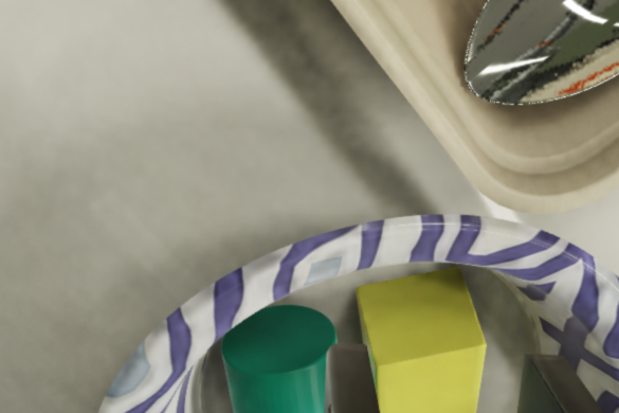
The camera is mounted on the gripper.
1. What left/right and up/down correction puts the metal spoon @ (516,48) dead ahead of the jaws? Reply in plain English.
Move 2.7 cm to the right and 5.4 cm up.
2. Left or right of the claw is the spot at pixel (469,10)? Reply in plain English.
Right, that's it.
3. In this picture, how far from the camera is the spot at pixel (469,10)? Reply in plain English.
Estimated at 23.7 cm.
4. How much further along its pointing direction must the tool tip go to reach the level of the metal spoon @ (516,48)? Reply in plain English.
Around 7.1 cm to go.
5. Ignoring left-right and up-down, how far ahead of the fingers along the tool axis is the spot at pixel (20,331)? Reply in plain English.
The spot at pixel (20,331): 9.4 cm.
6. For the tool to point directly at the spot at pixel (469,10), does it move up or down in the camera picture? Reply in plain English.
The gripper should go up.
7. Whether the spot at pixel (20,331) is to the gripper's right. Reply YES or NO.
NO.
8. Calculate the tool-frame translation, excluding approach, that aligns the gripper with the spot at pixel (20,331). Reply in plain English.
The alignment correction needed for the spot at pixel (20,331) in gripper coordinates is 9.8 cm to the left and 2.3 cm down.
